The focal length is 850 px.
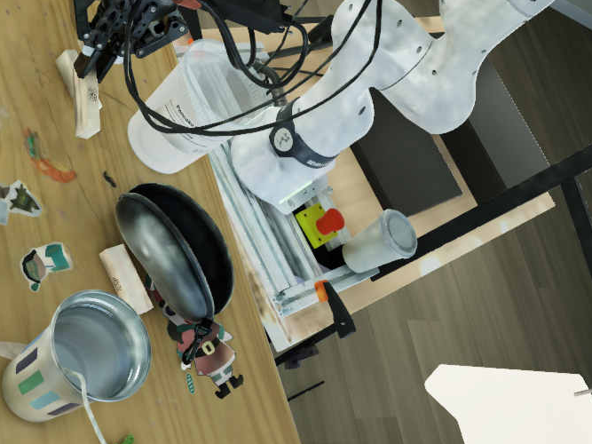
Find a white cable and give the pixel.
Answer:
(102, 440)

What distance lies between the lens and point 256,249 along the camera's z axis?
1.431 metres

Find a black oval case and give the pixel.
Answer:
[165,219]

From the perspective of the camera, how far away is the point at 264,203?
4.909 ft

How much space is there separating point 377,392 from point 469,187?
811mm

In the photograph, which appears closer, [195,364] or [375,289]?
[195,364]

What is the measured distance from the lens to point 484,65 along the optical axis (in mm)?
2211

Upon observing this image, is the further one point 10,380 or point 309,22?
point 309,22

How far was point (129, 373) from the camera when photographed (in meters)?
0.731

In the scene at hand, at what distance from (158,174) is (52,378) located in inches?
14.38

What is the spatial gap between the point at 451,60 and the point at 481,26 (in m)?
0.067

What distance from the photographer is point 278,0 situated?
771mm

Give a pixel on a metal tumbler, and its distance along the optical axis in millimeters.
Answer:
(94, 351), 769 millimeters

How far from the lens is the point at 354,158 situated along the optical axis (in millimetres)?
1770

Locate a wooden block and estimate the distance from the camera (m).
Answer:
(91, 121), 0.820 m

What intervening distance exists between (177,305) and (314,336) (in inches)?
25.20

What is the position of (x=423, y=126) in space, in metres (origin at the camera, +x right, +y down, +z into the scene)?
(0.192, -0.144, 1.289)

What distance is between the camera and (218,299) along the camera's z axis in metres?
0.947

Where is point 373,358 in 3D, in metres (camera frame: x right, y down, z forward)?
(0.235, 0.416, 2.624)

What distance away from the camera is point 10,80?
909 mm

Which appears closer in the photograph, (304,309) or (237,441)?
(237,441)
